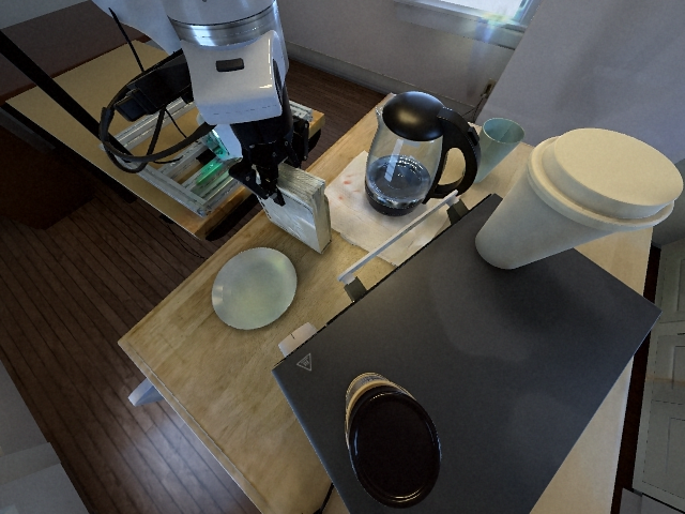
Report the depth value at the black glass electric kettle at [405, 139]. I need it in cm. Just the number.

34.9

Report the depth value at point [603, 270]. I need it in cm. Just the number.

23.6

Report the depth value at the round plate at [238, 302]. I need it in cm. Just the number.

42.9

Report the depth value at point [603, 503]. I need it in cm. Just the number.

30.1

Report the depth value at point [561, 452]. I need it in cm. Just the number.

17.1

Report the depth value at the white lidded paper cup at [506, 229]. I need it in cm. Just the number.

19.6

